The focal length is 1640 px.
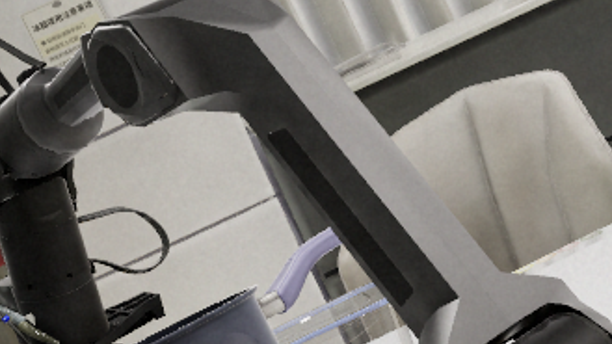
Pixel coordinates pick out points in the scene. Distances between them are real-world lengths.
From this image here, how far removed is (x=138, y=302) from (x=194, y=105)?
1.169ft

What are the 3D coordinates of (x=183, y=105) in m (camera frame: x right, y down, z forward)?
(-0.065, -0.035, 0.878)

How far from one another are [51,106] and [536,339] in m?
0.377

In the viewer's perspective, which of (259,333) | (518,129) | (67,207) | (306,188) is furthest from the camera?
(518,129)

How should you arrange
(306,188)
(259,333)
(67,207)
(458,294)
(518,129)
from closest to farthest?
(458,294), (306,188), (67,207), (259,333), (518,129)

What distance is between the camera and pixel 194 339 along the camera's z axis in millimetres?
1167

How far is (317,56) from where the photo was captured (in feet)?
2.834

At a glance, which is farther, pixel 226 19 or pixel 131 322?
pixel 131 322

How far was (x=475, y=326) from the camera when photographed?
0.805 metres

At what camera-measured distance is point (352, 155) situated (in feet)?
2.744

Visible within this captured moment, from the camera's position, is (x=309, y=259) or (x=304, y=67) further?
(x=309, y=259)

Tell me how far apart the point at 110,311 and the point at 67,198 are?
4.37 inches

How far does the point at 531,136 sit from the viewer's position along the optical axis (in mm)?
2434

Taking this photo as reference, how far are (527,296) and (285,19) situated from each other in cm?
19.4

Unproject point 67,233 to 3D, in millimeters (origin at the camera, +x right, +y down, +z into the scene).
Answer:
(-163, 42, 1134)

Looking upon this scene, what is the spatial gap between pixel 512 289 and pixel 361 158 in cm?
10.1

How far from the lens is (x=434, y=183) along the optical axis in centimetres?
251.0

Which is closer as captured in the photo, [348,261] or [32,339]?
[32,339]

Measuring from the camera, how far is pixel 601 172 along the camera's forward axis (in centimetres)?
228.8

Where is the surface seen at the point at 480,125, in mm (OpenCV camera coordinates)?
(267, -71, 2506)

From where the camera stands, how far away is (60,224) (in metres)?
1.129

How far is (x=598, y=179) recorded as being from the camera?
7.537 feet

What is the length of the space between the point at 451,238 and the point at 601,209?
1.518 metres
